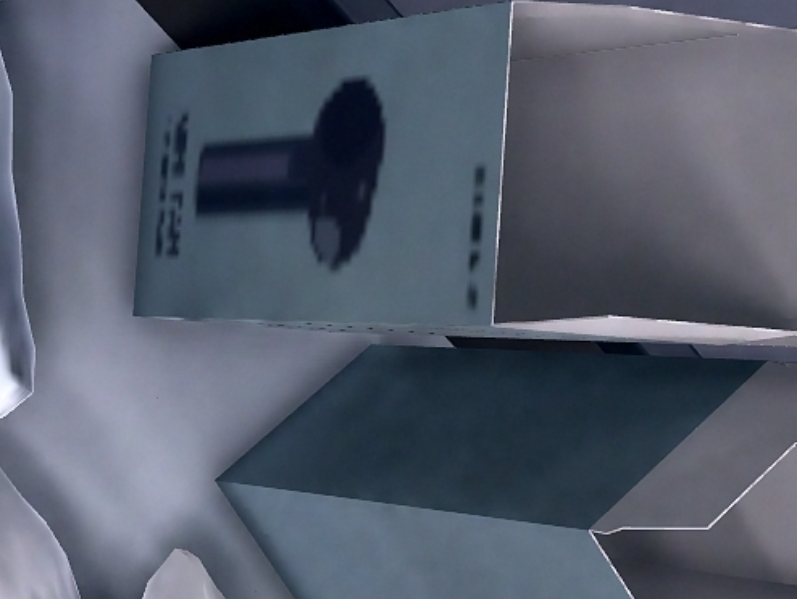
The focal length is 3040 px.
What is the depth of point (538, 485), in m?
0.682
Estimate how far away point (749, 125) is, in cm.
66.3
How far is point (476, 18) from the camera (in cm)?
65.5
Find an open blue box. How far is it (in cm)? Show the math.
Location: (278, 202)
Endpoints: (464, 335), (475, 6)
Span in the image = sqrt((475 - 464)**2 + (335 - 6)**2) = 329 px
Actual span ~ 7.1 cm
Distance from the camera = focal length * actual span / span in the image = 3040 * 7.1 / 329 = 65.6 cm
